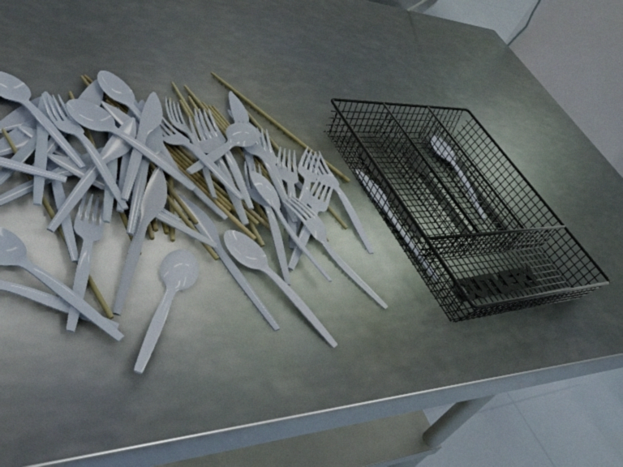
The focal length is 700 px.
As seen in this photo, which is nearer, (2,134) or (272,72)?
(2,134)

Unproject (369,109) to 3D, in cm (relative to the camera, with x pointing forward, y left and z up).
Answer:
(99.5, -8.2, 17.7)

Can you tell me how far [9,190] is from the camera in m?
0.610

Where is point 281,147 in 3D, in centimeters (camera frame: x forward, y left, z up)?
(83.5, 3.6, 10.3)

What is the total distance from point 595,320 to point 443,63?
21.61 inches

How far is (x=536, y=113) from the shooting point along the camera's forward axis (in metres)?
1.256

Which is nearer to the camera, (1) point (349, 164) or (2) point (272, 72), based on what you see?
(1) point (349, 164)

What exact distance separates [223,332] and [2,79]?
13.57 inches

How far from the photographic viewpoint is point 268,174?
2.554 feet

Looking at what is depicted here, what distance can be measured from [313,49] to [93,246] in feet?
1.819

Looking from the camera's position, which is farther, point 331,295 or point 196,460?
point 196,460

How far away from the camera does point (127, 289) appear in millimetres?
586

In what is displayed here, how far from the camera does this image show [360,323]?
688 millimetres

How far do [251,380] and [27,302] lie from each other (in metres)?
0.188

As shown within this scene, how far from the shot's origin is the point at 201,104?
2.674 ft

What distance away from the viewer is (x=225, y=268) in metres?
0.659

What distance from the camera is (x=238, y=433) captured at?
0.554 m
